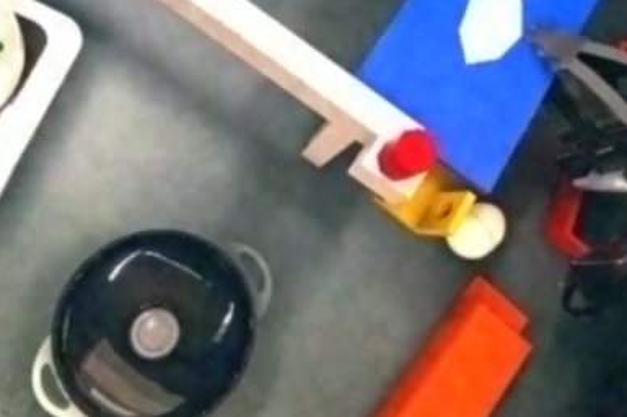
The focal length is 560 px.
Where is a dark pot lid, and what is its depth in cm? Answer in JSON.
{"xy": [124, 305], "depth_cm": 32.6}
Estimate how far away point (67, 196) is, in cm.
39.8
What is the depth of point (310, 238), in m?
0.428
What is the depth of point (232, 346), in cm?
33.7
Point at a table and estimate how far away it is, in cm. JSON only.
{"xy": [355, 111], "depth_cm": 31.5}
